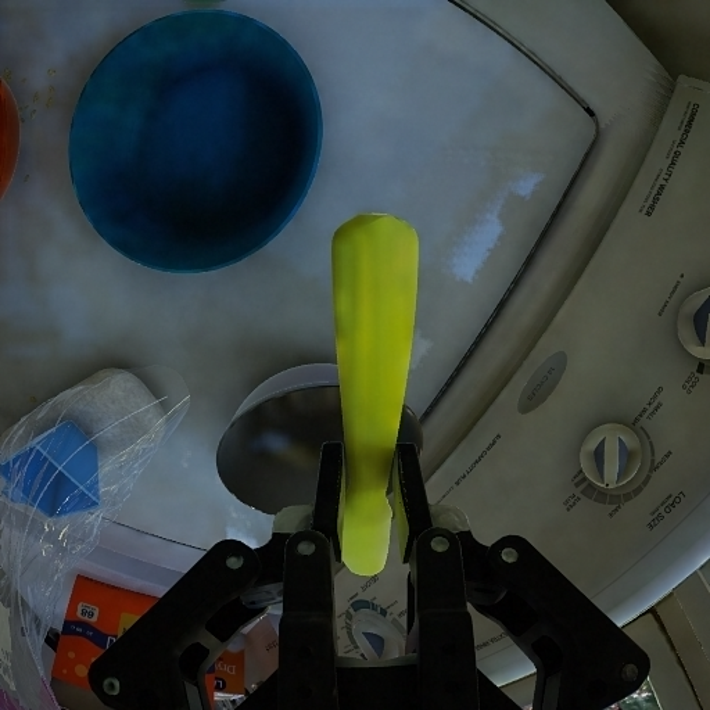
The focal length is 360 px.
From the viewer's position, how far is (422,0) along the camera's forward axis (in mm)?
124

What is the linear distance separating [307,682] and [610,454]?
0.182 metres

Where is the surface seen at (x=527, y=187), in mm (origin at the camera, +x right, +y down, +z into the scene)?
(103, -100, 185)

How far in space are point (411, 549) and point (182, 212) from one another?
0.179m

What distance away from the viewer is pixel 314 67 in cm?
13.8

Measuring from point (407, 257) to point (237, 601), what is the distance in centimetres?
10.8

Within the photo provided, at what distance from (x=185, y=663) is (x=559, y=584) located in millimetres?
100

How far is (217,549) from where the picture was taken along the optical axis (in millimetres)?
81

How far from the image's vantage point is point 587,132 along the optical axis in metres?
0.169

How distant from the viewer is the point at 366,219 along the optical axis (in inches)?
3.24

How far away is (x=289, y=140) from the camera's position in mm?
153

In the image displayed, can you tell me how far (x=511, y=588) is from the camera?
0.073m

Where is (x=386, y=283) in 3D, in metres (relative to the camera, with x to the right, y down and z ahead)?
(0.008, -0.018, 0.090)

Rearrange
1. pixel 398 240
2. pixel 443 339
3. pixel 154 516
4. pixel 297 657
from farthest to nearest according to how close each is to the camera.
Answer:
pixel 154 516 → pixel 443 339 → pixel 398 240 → pixel 297 657

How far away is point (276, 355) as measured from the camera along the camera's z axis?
0.215m

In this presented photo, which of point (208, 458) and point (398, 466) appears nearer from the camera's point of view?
point (398, 466)

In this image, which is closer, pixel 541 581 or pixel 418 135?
pixel 541 581
